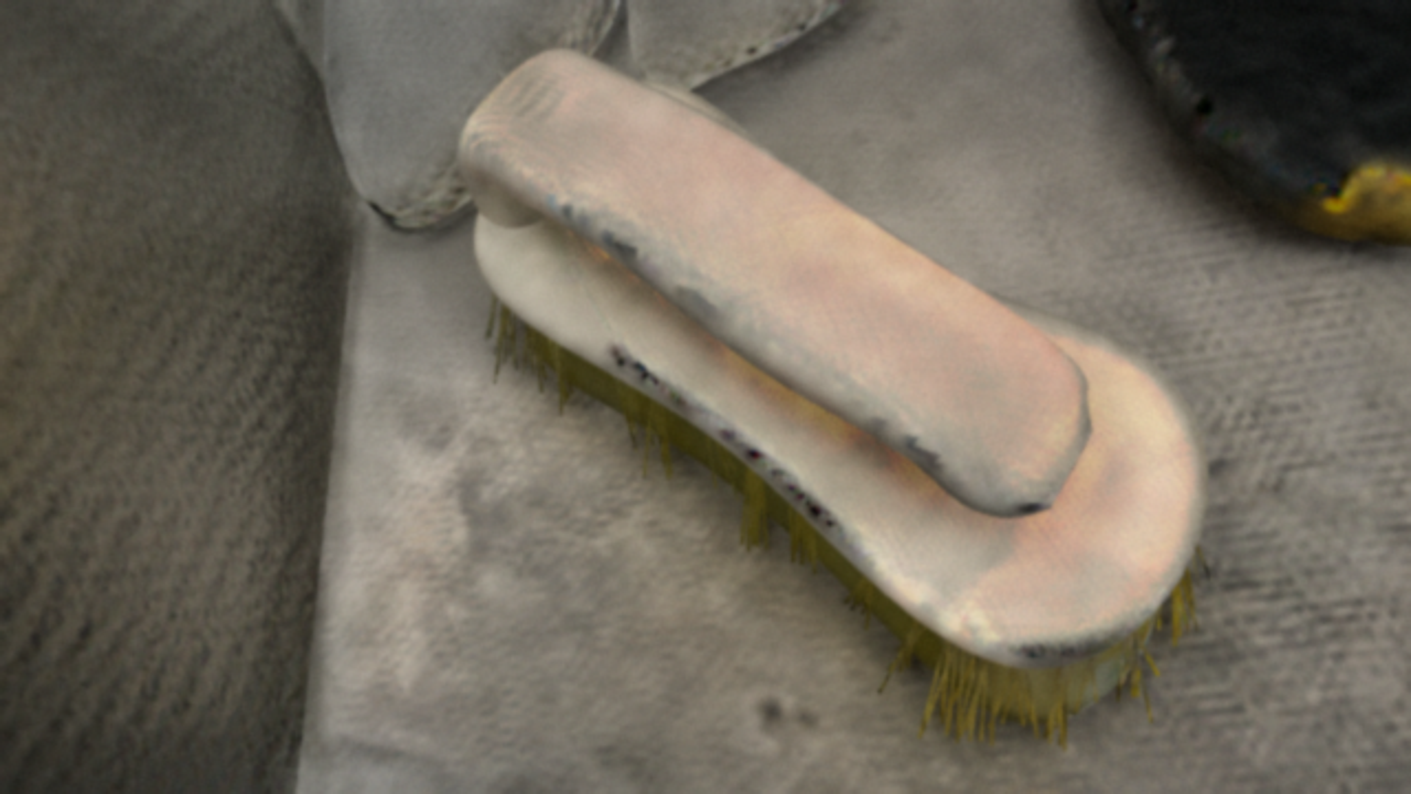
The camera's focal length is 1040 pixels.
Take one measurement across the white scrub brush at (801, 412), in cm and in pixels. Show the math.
Actual span ≈ 14.8 cm
Opposite edges: (476, 225), (1181, 632)
Span in pixels = √((1181 - 476)² + (632 - 225)²) = 814 px
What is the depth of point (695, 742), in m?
0.196
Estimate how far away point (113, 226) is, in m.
0.177
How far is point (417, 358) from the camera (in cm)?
24.2
